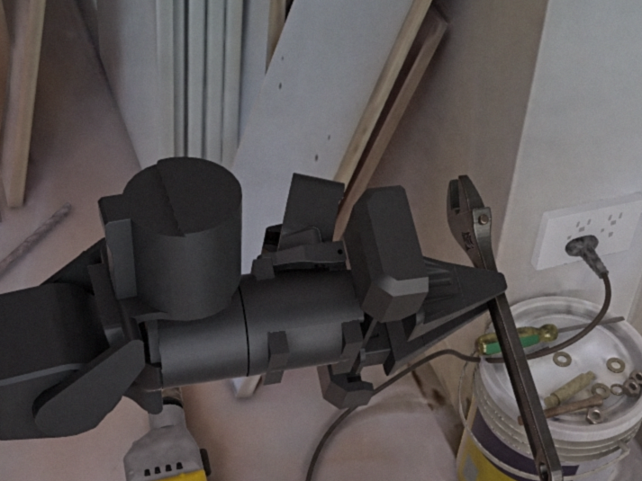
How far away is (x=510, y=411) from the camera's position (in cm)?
100.8

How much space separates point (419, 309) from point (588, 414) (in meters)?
0.502

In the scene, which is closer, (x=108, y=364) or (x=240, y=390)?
(x=108, y=364)

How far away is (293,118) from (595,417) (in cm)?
45.6

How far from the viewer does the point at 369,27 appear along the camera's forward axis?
1.026 metres

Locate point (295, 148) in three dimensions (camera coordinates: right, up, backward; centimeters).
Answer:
(-2.7, 10.0, -115.5)

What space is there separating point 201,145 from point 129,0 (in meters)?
0.213

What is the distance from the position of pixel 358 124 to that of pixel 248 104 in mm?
365

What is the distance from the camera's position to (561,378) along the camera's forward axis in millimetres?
1039

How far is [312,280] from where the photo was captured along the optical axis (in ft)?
1.901

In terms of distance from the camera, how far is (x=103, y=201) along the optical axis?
510 mm

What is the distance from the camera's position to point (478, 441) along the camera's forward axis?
1048 millimetres

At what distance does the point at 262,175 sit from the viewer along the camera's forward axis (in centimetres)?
122.7

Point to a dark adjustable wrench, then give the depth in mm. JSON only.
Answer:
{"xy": [511, 361], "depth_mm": 600}

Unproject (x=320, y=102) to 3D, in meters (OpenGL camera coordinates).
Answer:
(-0.001, 0.146, -1.110)

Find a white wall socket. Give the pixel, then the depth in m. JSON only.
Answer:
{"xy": [558, 231], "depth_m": 1.033}

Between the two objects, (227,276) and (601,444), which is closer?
(227,276)

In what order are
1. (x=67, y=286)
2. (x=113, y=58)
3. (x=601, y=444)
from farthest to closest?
(x=113, y=58) > (x=601, y=444) > (x=67, y=286)

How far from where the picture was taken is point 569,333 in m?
1.083
